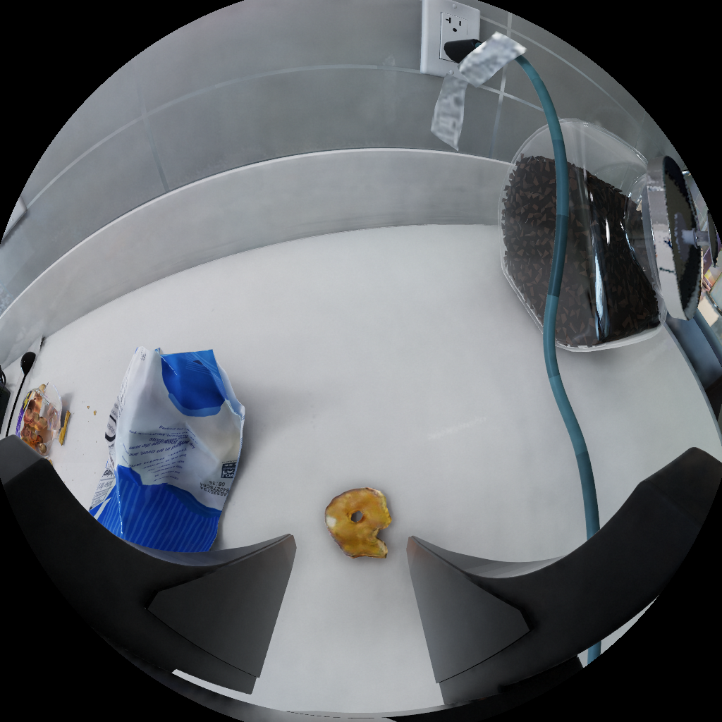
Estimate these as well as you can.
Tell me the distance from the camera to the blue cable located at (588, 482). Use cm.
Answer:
9.3
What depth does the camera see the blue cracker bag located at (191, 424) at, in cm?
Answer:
12.7
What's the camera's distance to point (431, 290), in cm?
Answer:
23.4
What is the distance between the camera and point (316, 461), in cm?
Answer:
15.0
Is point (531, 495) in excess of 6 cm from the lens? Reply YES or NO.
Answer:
YES
